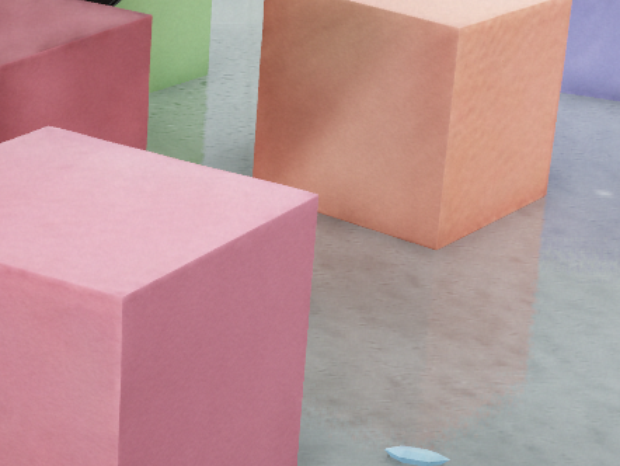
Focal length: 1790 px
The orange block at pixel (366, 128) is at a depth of 47 centimetres.
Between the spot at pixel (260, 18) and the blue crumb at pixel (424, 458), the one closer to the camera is the blue crumb at pixel (424, 458).
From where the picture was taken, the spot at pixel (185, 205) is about 31 centimetres away.
